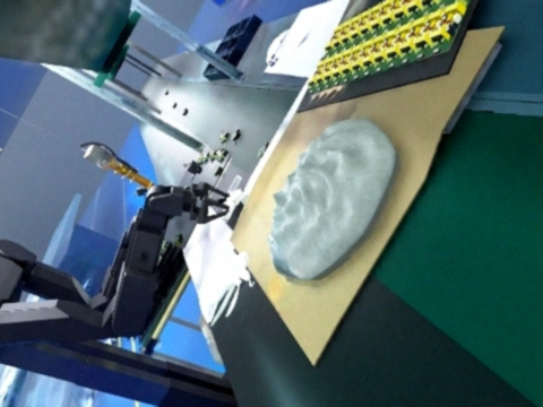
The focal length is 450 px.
[request] what depth is pixel (197, 110) at
[mm]
[reply] The distance from the camera to pixel (197, 110) is 2419 mm.
[request] Estimate the extra distance from the camera to pixel (17, 248) compared with the brown cardboard sheet at (412, 115). [mm]
[reply] Along the optical axis, pixel (17, 248) is offset behind the brown cardboard sheet at (412, 115) by 802 mm.
[request] Depth comparison between the white strip at (257, 171) and pixel (324, 172): which is farther?
[reply] Comparing pixel (324, 172) and the white strip at (257, 171), the more distant object is the white strip at (257, 171).
